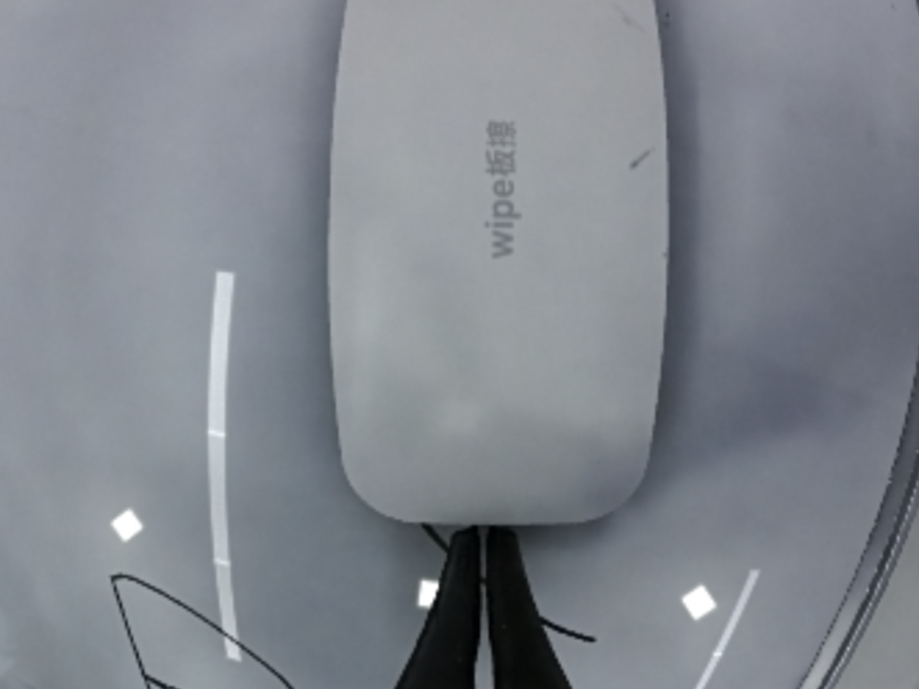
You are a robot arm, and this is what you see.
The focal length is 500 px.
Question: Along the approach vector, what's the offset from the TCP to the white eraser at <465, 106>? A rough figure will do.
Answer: It's 2 cm.

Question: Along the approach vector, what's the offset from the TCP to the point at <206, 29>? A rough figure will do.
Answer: It's 7 cm.

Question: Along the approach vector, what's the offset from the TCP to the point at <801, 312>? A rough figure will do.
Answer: It's 4 cm.

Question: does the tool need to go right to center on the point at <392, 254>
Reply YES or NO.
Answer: NO

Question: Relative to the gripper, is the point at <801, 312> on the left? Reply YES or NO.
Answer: NO

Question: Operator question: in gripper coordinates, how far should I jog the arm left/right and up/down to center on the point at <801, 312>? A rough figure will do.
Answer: Move 8 cm right and 4 cm up.

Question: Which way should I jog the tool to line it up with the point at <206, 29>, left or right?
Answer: Easy: left.

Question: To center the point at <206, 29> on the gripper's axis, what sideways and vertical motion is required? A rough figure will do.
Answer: It's 8 cm left and 11 cm up in the gripper's frame.

